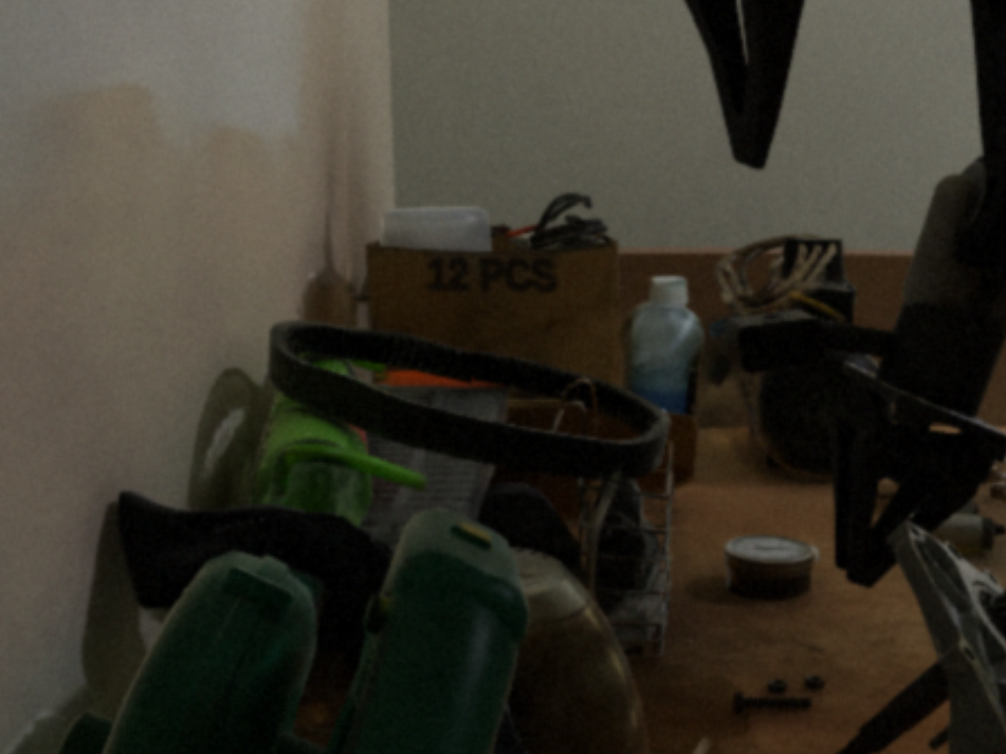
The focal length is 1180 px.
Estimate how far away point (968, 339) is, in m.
0.534
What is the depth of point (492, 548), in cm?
31.8
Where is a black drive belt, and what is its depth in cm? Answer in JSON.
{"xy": [326, 389], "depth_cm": 60.5}
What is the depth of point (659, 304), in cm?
108.2
